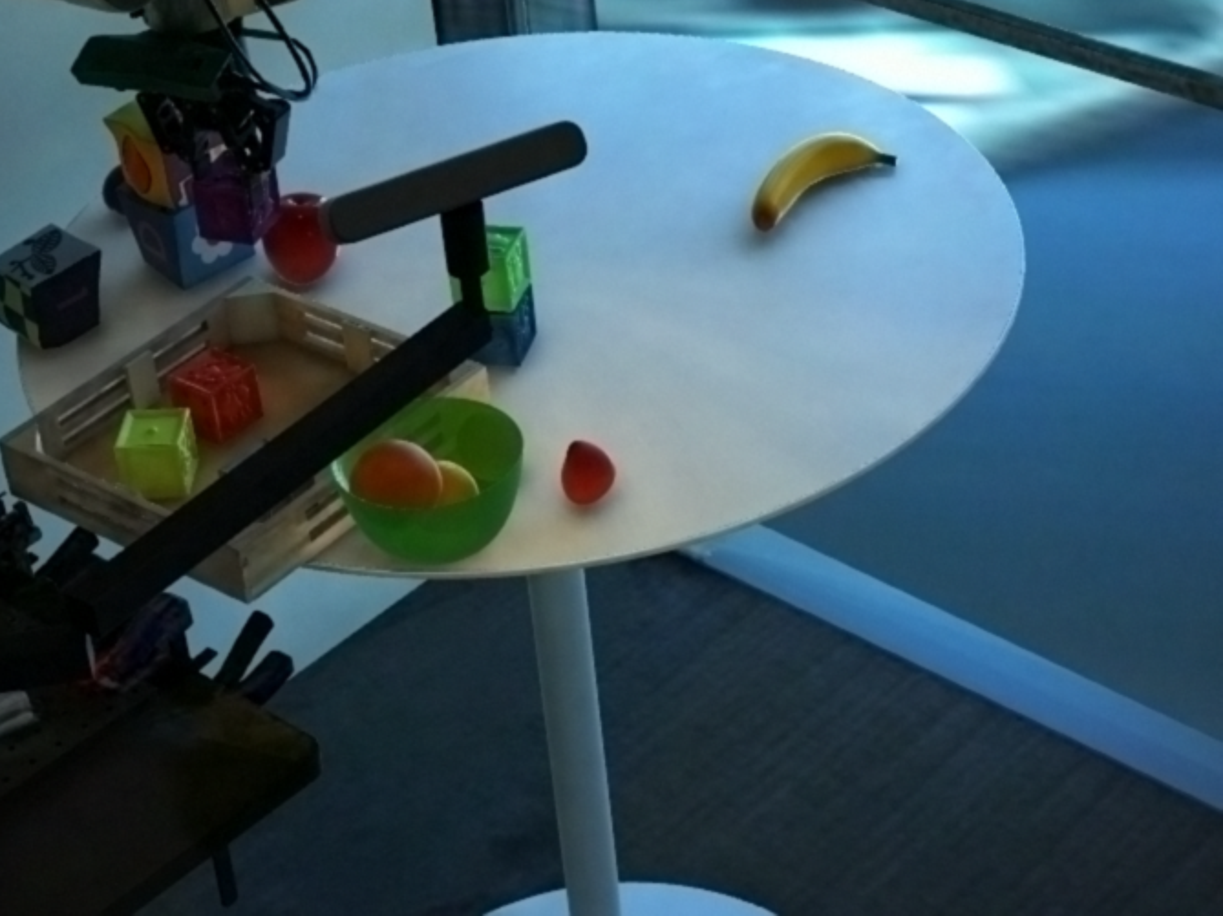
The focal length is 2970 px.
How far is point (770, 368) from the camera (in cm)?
253.5
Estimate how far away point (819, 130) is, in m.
2.87
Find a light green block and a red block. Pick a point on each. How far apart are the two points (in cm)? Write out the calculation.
Light green block: pixel (150, 454), depth ≈ 243.7 cm
Red block: pixel (216, 383), depth ≈ 249.7 cm
Offset in the image plane ≈ 7.6 cm
Depth offset = 249.7 - 243.7 = 6.0 cm
Total distance = sqrt(offset in the image plane^2 + depth offset^2) = sqrt(7.6^2 + 6.0^2) = 9.7 cm
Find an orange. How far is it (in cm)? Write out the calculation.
Location: (417, 476)
Opposite edges: (349, 474), (440, 474)
Apparent size = 440 - 349 = 91 px
Real size ≈ 7.0 cm
Distance from the camera = focal length * real size / apparent size = 2970 * 7.0 / 91 = 228.5 cm
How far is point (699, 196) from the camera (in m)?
2.79
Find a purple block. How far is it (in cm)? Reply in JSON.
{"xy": [231, 220], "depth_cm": 252.9}
